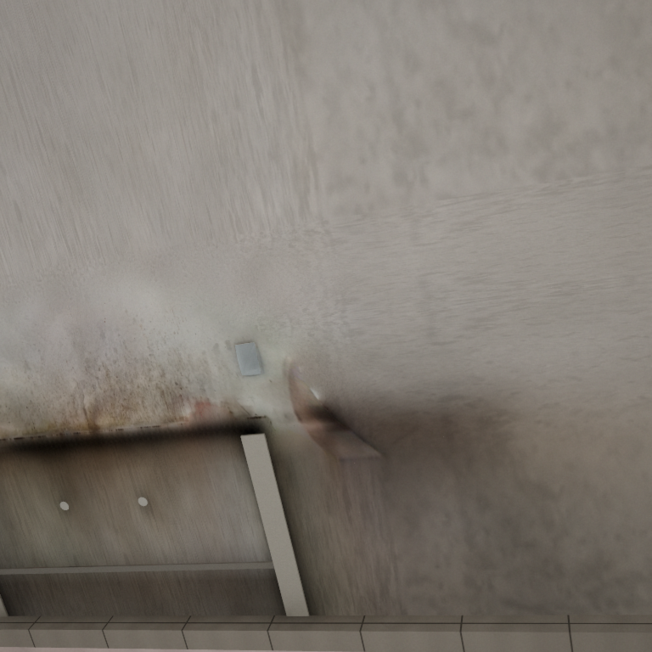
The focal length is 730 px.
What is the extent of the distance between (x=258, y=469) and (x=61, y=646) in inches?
55.01

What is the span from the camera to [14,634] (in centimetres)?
341.0

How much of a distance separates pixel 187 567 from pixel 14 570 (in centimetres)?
90.6

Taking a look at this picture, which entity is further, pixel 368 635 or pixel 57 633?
pixel 57 633

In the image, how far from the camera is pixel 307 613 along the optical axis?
3.05 m

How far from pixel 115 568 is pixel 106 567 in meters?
0.04

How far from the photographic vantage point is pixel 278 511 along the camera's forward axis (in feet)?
9.60

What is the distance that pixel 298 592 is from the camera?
3.03 m

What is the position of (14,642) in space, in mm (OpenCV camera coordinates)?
(-1470, 1490, 3428)

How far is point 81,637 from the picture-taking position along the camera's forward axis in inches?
130.20

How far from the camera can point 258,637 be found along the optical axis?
3.05 m

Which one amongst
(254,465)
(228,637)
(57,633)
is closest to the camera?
(254,465)

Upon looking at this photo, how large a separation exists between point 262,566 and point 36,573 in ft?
3.72

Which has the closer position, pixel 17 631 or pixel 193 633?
pixel 193 633

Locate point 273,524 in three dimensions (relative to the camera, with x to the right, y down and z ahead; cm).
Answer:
(-21.2, 80.4, 295.1)

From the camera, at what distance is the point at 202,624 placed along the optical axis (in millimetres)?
3152

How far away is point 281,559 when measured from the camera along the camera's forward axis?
299.7 centimetres

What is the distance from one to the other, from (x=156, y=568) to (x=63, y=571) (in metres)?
0.49

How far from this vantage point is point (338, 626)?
296.3cm

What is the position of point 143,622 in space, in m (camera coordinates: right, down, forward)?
(-0.817, 1.325, 3.250)

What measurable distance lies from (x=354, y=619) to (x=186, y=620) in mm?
770

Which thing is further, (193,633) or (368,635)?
(193,633)

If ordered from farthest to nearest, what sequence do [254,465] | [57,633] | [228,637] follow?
1. [57,633]
2. [228,637]
3. [254,465]
